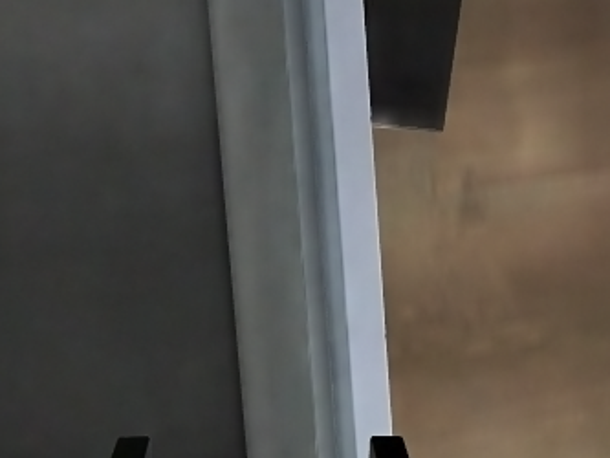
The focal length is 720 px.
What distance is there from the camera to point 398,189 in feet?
2.226

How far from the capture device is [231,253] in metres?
0.500

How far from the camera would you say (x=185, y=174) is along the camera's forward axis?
50.0 centimetres

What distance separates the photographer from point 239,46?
1.288 feet

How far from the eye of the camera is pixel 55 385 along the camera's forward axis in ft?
1.602

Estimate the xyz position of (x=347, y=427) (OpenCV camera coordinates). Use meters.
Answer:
(0.017, 0.081, 0.293)

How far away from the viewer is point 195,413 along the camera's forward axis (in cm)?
51.4

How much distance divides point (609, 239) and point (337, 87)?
55.6cm

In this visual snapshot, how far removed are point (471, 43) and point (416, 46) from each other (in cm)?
18.9

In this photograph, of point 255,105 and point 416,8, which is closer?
point 255,105

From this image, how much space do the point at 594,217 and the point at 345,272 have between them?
1.744 feet

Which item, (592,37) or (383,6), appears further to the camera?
(592,37)

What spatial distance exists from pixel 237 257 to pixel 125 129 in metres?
0.118

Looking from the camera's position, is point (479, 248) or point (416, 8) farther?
point (479, 248)

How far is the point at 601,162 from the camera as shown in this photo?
73.0 cm

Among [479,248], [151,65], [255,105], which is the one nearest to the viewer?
[255,105]

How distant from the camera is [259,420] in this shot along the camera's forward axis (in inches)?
17.82

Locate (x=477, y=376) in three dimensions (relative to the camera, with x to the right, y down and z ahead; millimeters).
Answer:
(169, 145, 715)

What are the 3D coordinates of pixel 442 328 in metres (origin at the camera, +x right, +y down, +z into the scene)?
(0.132, 0.097, 0.702)

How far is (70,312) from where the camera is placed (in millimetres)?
487

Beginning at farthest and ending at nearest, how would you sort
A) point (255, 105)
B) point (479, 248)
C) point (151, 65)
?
point (479, 248) > point (151, 65) > point (255, 105)

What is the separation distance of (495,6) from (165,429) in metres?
0.485

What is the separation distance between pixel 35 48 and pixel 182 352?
231 millimetres
